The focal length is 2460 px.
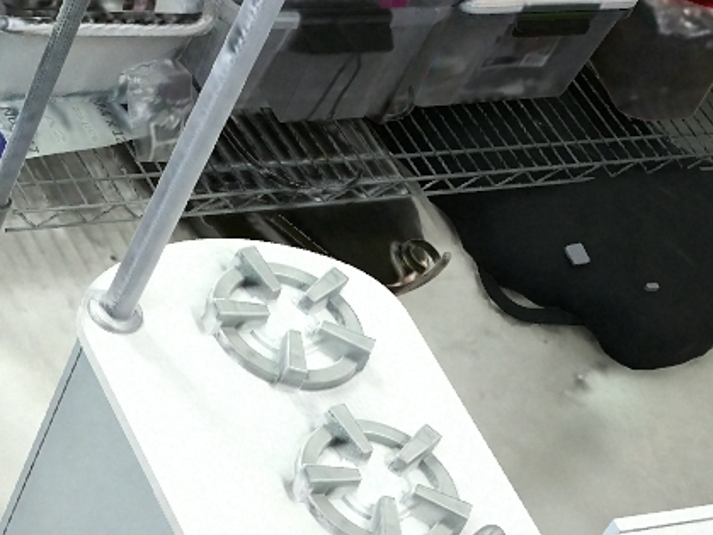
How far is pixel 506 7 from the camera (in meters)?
2.69

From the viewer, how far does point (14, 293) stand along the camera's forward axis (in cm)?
252.7

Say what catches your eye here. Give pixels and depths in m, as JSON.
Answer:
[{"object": "black backpack", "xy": [620, 247], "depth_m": 2.835}]

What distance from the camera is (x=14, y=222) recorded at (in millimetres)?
2605

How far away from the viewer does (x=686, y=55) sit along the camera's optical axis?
2860 mm

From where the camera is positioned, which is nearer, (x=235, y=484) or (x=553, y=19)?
(x=235, y=484)

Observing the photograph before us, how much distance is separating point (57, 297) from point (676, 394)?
29.27 inches

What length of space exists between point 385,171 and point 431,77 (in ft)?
0.42

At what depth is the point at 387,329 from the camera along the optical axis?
6.572ft

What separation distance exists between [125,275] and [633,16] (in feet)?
3.91

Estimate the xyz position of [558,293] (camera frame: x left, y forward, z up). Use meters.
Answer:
(-0.232, 2.823, -0.030)

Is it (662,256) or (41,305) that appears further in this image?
(662,256)

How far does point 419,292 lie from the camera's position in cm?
278.2

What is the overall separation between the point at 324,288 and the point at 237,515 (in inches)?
9.98

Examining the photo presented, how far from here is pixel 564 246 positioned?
281.1cm

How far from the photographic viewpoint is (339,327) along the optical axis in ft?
6.38

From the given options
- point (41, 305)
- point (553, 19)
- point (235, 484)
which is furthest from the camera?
point (553, 19)

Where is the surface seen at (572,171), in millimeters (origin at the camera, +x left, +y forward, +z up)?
(-253, 2891, 113)
